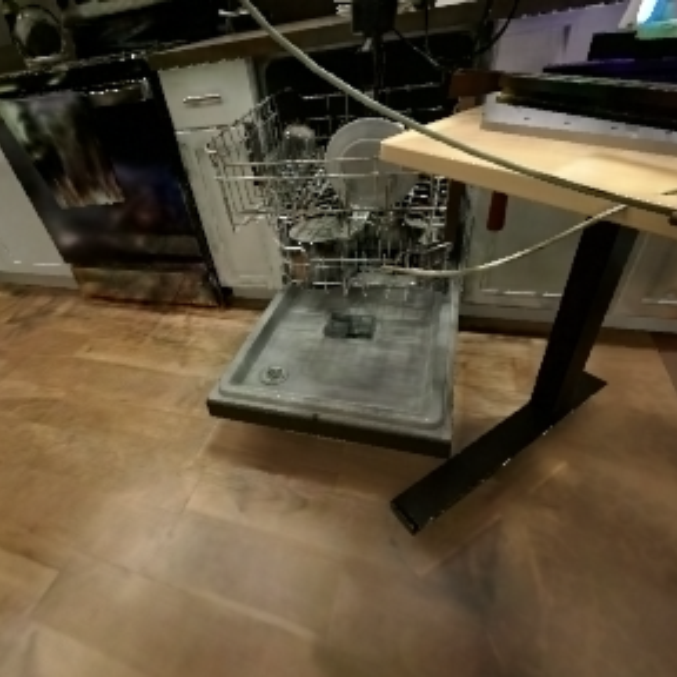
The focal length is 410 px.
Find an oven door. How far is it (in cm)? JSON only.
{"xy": [111, 191], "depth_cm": 145.3}
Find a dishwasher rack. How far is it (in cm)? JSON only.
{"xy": [252, 137], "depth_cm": 103.6}
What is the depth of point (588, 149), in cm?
36.5
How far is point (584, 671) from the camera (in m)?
0.711
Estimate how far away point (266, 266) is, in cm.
155.1
